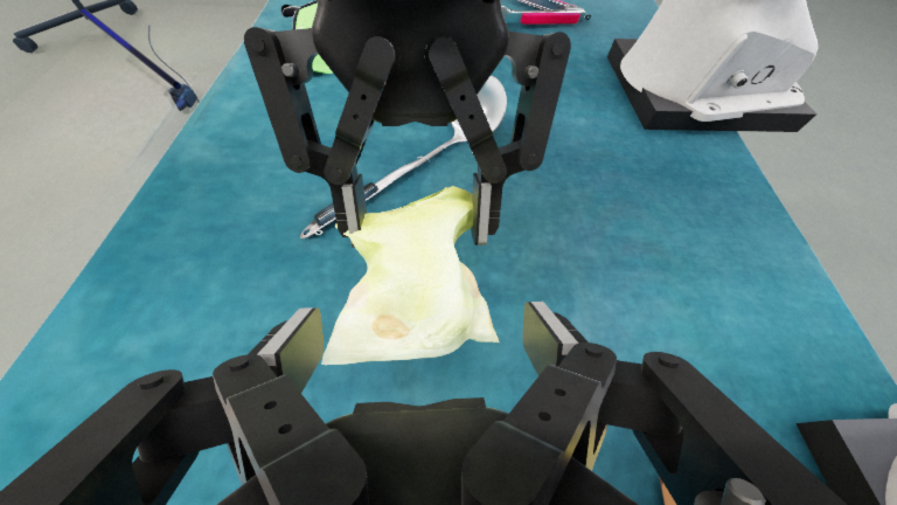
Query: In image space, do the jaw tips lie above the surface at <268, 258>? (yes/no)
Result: No
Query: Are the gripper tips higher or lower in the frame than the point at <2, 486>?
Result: Higher
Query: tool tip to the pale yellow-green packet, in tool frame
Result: Left: 7 mm / up: 6 mm / forward: 12 mm
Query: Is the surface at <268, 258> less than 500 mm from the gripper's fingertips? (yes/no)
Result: Yes
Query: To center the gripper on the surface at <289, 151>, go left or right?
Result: Left
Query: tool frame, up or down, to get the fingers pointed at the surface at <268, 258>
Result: Down
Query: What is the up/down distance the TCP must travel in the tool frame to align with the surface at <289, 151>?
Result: Up: 72 mm
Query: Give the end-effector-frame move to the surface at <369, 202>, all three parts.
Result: Left: 58 mm / up: 30 mm / forward: 211 mm
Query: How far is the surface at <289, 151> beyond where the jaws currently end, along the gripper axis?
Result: About 34 mm
